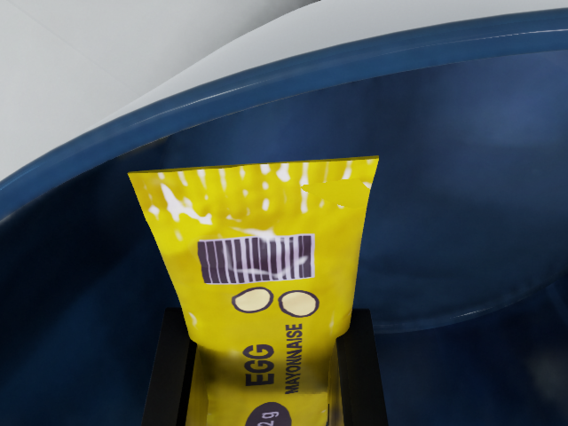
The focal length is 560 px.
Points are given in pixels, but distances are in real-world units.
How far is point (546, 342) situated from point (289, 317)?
108 mm

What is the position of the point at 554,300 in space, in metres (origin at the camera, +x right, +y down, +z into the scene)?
(0.077, 0.025, 0.161)

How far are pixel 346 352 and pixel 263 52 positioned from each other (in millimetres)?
62

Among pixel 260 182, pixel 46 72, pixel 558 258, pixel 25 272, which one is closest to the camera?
pixel 260 182

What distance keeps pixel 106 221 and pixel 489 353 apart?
0.12 meters

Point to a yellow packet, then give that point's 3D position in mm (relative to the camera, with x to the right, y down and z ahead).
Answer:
[279, 238], at (-1, 3, 74)

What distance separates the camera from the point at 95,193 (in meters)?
0.10

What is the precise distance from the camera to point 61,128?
0.420ft

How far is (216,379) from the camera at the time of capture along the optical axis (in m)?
0.10

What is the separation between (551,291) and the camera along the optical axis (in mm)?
161

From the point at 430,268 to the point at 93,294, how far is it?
3.63 inches

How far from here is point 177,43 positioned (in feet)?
0.37

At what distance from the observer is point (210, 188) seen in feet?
0.22

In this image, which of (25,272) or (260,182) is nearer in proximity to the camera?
(260,182)

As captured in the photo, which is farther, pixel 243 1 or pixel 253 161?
pixel 253 161

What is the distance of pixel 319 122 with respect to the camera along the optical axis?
0.12 metres

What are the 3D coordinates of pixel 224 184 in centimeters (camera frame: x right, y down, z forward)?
(-0.7, -0.3, 6.6)

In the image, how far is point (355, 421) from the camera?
0.09 m
